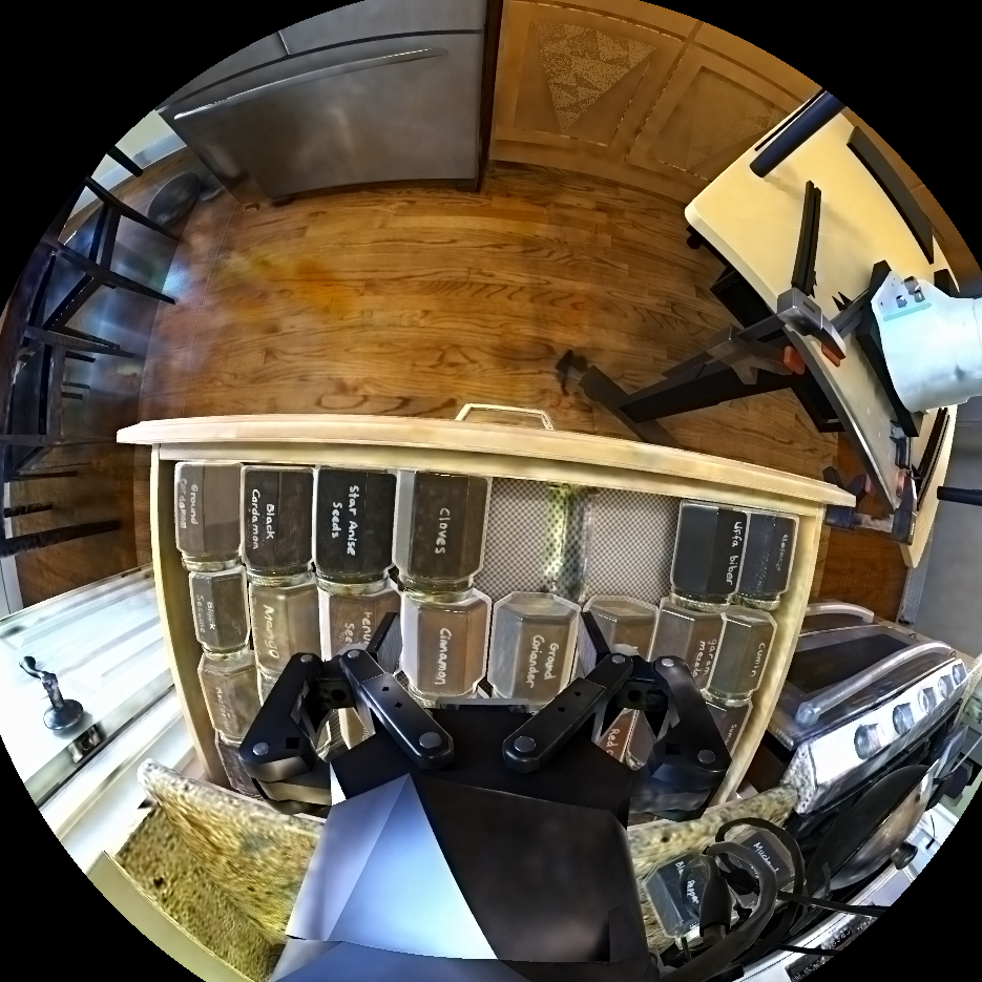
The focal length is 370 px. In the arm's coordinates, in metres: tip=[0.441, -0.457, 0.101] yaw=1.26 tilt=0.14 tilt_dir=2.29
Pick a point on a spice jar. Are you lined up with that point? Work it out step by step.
Spice jar: pixel (440, 528)
Going straight down, the gripper lands at: (483, 562)
Gap right in the picture ≈ -0.031 m
Gap up in the picture ≈ 0.034 m
Picture right, in the arm's axes = (cos(yaw), sin(yaw)) = (cos(1.26), sin(1.26)) = (0.306, 0.952)
Picture up, in the arm's axes = (-sin(yaw), cos(yaw)) = (-0.952, 0.306)
Move = gap right × picture right + gap up × picture up = -0.031 × (0.306, 0.952) + 0.034 × (-0.952, 0.306) = (-0.042, -0.019) m
Goal = tip + move = (0.441, -0.457) + (-0.042, -0.019) = (0.399, -0.476) m
Distance to move = √((-0.042)² + (-0.019)²) = 0.046 m
Lined up (within 0.02 m)? 0.046 ≥ 0.02, so no
